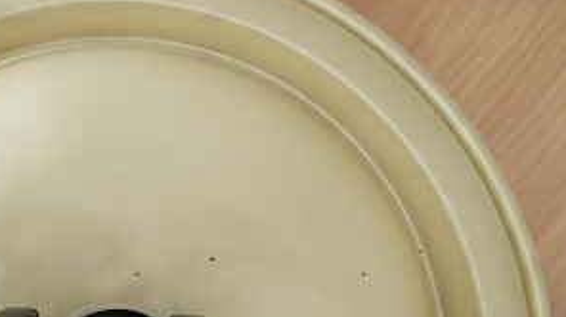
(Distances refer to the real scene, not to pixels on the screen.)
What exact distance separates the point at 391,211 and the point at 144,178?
0.051 meters

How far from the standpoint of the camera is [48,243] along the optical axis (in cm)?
12.8

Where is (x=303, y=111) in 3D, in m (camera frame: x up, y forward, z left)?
(0.010, 0.147, -0.004)

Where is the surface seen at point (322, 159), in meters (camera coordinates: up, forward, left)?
(0.000, 0.145, -0.008)

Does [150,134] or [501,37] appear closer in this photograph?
[150,134]

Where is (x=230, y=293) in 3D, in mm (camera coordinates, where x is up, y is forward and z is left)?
(-25, 133, 10)

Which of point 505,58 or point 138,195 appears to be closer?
point 138,195

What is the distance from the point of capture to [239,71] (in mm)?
146

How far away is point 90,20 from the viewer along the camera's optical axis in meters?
0.140

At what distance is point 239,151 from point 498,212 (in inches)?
2.05

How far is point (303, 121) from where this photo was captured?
146 millimetres

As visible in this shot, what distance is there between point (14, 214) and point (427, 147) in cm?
8.0

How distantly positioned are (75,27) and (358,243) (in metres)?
0.071

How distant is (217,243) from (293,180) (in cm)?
2.0

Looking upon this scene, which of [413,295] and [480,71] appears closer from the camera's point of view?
[413,295]

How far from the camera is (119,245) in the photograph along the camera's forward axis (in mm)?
130

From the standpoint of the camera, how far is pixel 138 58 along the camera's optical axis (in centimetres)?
14.2

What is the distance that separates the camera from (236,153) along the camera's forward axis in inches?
5.47

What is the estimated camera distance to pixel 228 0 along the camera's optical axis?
0.459 feet

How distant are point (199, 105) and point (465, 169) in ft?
0.177

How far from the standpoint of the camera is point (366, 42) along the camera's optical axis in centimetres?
14.2
